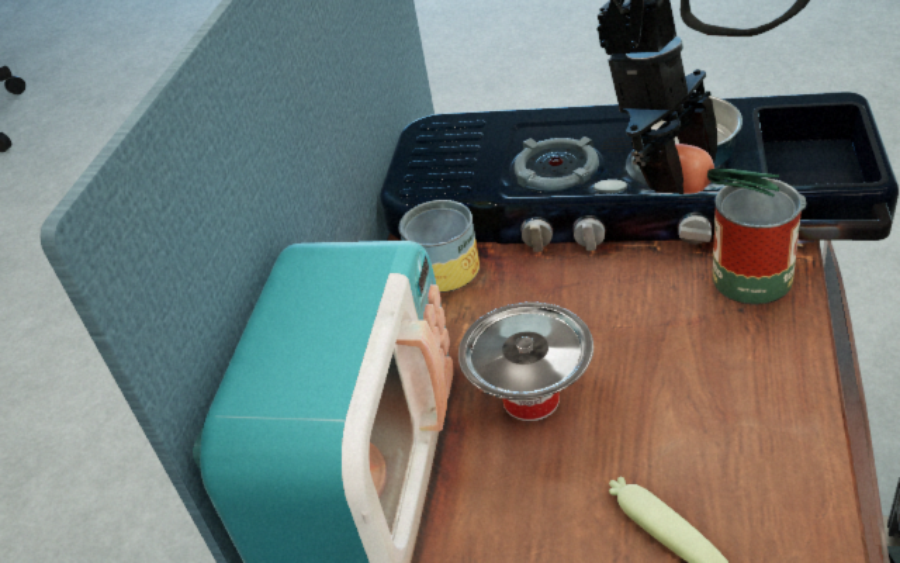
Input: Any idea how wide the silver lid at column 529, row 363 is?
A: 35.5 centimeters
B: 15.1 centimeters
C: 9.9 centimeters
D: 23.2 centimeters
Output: C
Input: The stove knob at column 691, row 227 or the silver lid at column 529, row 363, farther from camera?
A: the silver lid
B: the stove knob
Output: B
